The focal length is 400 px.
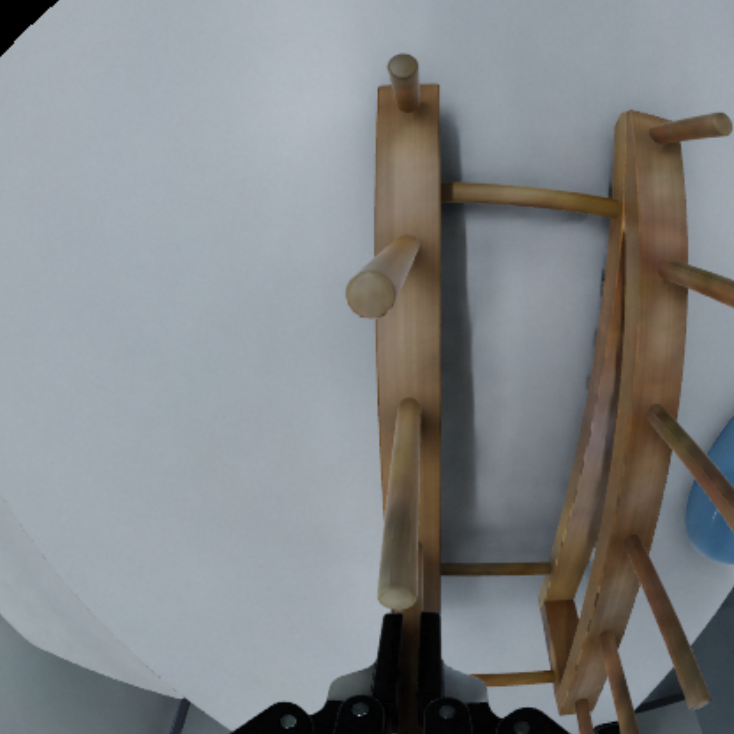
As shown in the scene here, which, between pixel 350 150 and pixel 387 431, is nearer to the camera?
pixel 387 431

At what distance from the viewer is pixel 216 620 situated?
1.106 feet

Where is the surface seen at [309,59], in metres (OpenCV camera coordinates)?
(-0.033, -0.144, 0.151)

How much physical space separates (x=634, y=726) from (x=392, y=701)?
4.74 inches

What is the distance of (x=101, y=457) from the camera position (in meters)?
0.264

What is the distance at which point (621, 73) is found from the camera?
0.420 feet

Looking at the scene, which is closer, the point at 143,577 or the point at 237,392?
the point at 237,392

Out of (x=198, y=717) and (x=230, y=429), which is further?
(x=198, y=717)

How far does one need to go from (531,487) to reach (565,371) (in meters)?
0.079

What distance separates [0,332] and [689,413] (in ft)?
1.614

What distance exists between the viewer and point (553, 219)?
0.164m

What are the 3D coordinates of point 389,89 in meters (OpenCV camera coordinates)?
(0.003, -0.107, 0.130)

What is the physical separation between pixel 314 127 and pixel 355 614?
346 millimetres

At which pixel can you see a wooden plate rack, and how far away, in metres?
[655, 314], 0.123 metres

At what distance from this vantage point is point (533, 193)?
0.143 metres

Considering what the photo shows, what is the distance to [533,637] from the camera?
289 millimetres

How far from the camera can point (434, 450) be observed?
0.144m

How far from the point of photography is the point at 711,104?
4.72 inches
